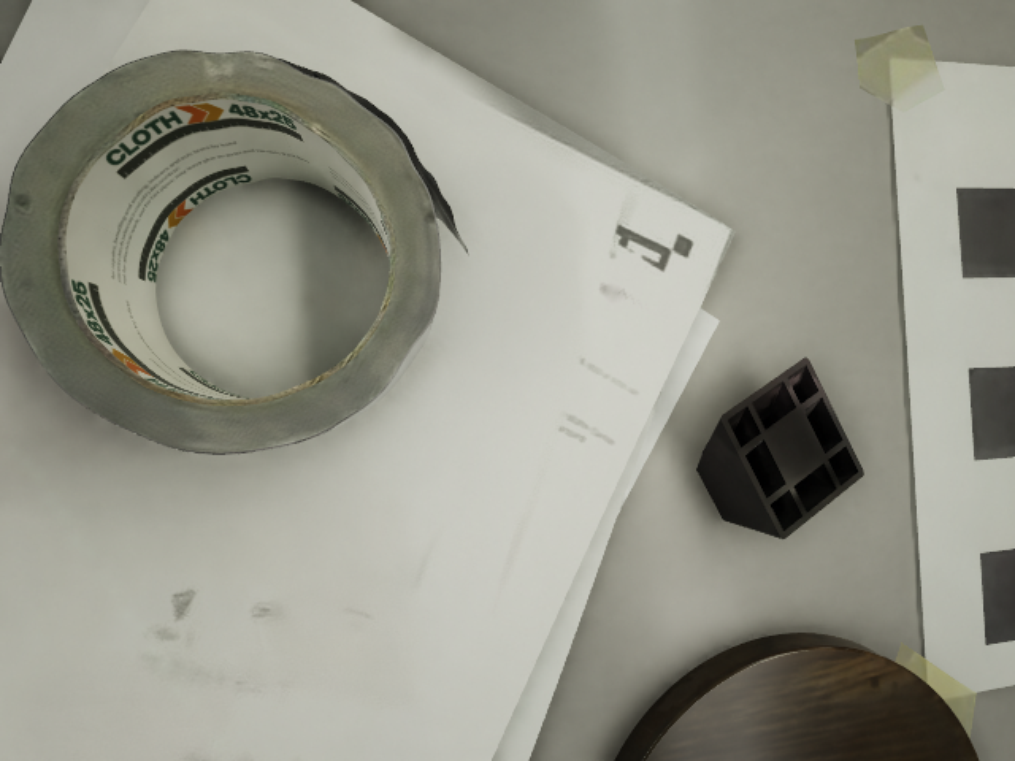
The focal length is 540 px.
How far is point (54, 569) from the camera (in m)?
0.167
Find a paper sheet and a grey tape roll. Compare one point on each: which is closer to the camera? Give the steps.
Paper sheet: pixel (525, 739), depth ≈ 19.6 cm
Grey tape roll: pixel (107, 156), depth ≈ 13.2 cm
Depths: 13.2 < 19.6
Closer to the camera: grey tape roll
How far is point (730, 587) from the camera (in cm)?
21.7
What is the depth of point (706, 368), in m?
0.218
